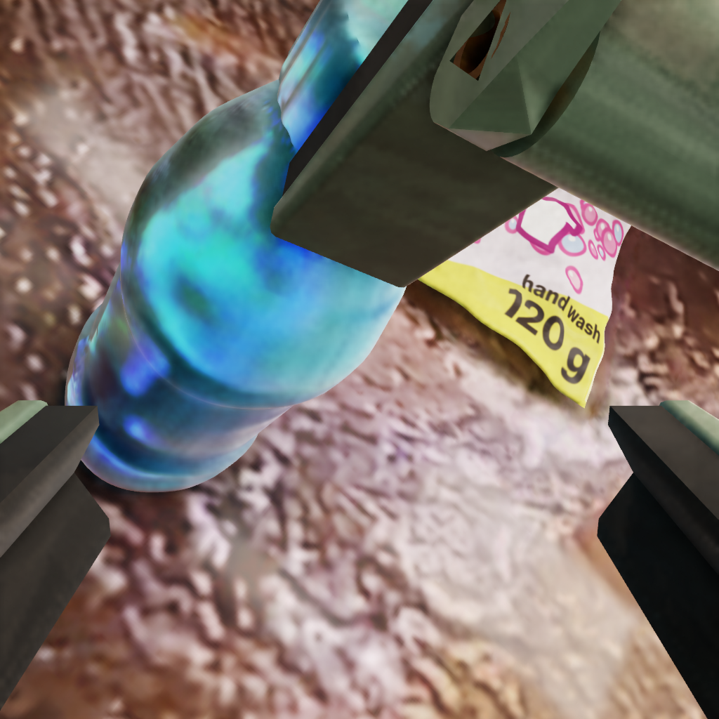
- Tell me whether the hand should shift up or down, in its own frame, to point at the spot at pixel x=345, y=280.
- Up.
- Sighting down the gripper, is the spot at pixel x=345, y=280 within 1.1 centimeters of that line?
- No.
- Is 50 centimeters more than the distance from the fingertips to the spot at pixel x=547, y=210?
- Yes.
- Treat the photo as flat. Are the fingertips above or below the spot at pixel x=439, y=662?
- Above.
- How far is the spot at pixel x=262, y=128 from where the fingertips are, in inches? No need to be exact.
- 2 inches.
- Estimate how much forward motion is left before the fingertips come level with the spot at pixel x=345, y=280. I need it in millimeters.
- 7 millimeters.
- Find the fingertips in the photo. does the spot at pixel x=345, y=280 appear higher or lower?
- Higher.
